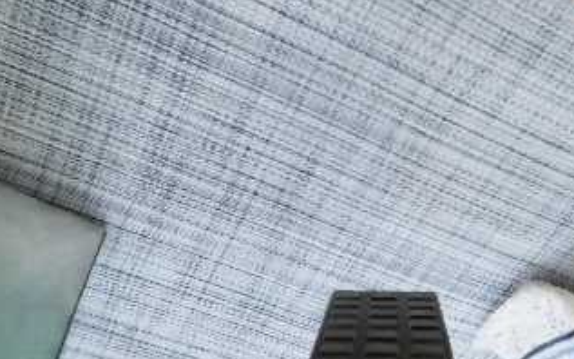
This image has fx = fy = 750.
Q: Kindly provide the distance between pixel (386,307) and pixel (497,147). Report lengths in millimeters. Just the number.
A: 114
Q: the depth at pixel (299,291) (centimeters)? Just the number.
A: 40.7
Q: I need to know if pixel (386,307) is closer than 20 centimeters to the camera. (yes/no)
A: no
